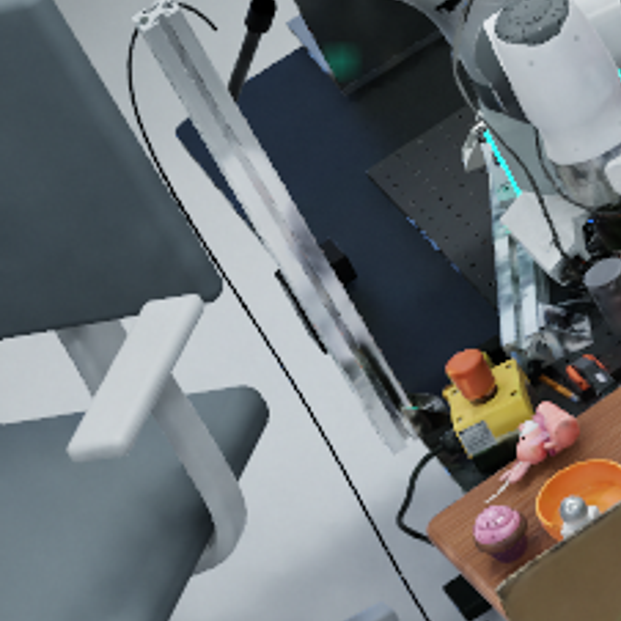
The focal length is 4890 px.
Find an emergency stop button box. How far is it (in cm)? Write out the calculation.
Position in the image: (490, 399)
Opposite edges: (486, 472), (494, 365)
Size in the image = √((494 − 486)² + (472 − 365)²) = 107 px
Actual size ≈ 10.4 cm
Distance = focal length × actual size ÷ size in the image = 4890 × 10.4 ÷ 107 = 475.3 cm
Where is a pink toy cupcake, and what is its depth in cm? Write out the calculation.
Position in the image: (495, 523)
Opposite edges: (500, 505), (500, 563)
Size in the image = 563 − 505 = 58 px
Actual size ≈ 5.3 cm
Distance = focal length × actual size ÷ size in the image = 4890 × 5.3 ÷ 58 = 446.8 cm
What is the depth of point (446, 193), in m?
5.03
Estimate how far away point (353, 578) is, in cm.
586.2
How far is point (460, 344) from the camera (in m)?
4.81
